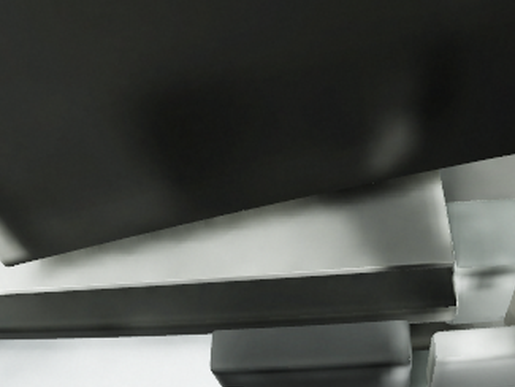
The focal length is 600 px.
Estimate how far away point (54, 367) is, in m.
0.288
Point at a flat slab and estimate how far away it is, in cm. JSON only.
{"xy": [393, 298], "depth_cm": 25.3}
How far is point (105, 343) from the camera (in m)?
0.293
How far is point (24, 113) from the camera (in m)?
0.192
